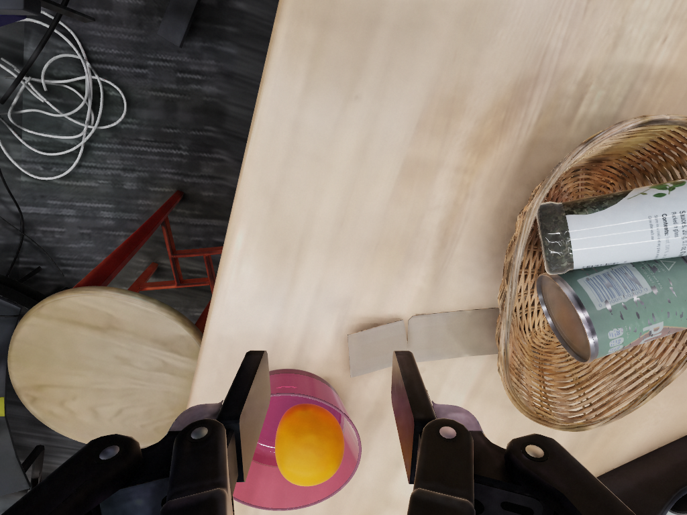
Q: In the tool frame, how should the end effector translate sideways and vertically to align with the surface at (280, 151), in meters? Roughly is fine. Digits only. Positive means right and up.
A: (-0.04, 0.07)
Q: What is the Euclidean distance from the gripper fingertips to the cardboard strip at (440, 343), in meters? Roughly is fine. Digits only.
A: 0.21
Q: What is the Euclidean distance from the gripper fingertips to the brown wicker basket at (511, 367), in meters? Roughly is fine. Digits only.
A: 0.22
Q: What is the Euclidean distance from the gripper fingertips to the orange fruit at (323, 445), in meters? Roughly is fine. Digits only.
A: 0.19
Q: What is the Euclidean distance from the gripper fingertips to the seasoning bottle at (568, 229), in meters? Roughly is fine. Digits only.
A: 0.18
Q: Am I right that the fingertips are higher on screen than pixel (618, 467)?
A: yes
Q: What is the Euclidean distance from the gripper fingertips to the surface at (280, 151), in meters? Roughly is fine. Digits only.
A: 0.17
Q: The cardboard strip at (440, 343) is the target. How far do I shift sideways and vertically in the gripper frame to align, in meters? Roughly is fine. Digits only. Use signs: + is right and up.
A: (0.09, -0.08)
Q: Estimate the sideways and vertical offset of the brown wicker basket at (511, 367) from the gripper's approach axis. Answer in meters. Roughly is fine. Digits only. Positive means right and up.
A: (0.14, -0.09)
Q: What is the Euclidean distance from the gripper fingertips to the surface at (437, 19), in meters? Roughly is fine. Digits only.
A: 0.22
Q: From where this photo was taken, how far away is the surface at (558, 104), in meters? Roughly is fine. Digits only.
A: 0.26
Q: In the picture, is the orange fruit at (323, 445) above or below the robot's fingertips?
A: below
